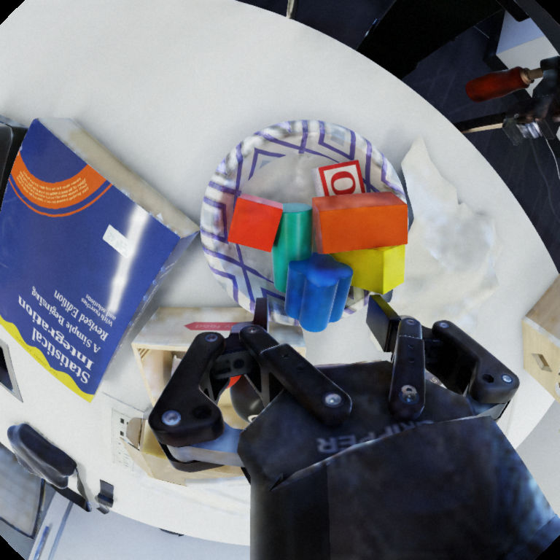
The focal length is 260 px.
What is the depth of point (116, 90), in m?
0.157
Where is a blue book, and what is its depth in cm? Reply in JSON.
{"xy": [60, 222], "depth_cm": 15.0}
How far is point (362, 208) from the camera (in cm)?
14.8
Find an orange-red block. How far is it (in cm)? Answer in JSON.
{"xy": [382, 230], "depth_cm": 15.3}
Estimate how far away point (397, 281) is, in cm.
16.7
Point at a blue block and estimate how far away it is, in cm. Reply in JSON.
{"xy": [314, 278], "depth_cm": 15.9}
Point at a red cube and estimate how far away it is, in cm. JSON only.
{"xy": [254, 230], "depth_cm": 16.1}
